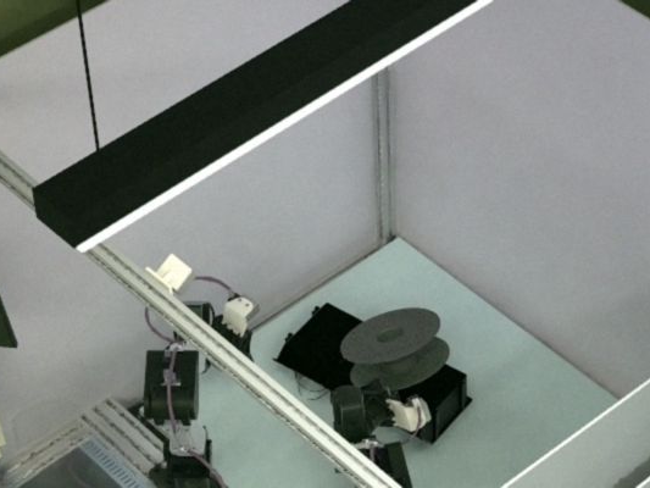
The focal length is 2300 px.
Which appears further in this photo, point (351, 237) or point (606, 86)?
point (351, 237)

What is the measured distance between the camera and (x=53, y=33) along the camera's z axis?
3.952 meters

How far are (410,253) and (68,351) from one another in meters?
0.825

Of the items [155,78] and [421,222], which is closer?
[155,78]

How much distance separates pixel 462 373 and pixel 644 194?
1.879ft

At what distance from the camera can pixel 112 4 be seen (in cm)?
401.1

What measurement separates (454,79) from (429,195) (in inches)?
14.41

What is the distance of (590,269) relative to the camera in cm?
443.3

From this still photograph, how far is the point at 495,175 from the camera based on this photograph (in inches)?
178.11

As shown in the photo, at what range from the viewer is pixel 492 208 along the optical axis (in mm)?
4596

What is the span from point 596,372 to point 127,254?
0.974m

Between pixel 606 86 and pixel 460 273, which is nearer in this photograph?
pixel 606 86

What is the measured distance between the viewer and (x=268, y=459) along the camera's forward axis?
447.7 cm

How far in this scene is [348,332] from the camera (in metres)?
4.604

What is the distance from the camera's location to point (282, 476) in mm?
4444

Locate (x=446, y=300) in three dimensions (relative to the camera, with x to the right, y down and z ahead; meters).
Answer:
(0.253, 0.117, 4.769)

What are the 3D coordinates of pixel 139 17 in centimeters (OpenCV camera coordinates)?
(-32.9, -40.1, 407.5)
